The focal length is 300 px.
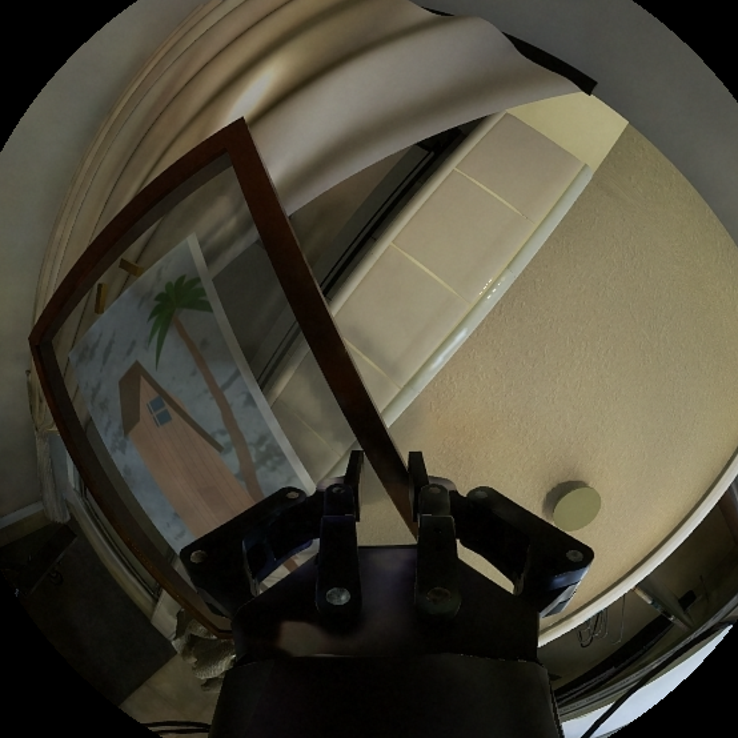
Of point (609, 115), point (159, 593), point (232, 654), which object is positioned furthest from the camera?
point (159, 593)

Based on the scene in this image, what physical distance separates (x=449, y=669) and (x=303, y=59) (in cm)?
42.5

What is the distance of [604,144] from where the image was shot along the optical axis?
0.679 ft

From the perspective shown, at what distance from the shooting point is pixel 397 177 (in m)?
0.37

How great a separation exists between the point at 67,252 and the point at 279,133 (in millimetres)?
495

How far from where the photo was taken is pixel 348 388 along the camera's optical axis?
0.491 ft

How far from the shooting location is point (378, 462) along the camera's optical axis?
0.16 meters

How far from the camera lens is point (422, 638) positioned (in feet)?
0.17

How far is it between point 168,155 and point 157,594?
1.61 meters

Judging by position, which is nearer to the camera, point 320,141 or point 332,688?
point 332,688

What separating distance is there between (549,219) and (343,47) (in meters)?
0.29

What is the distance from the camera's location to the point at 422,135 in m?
0.20

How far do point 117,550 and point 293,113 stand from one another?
5.655 feet

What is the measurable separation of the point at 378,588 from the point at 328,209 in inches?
17.83

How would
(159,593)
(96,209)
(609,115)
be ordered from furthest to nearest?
(159,593) → (96,209) → (609,115)

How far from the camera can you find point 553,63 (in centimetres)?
14.0

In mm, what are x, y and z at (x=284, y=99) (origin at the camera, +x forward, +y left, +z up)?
(205, 88, 264)

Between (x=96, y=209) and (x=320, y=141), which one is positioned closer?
(x=320, y=141)

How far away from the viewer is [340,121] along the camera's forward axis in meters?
0.22

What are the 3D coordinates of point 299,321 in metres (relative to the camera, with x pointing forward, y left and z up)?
(0.144, 0.034, 0.023)

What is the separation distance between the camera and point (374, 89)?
7.78 inches

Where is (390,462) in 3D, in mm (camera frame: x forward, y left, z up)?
(157, -12, -51)
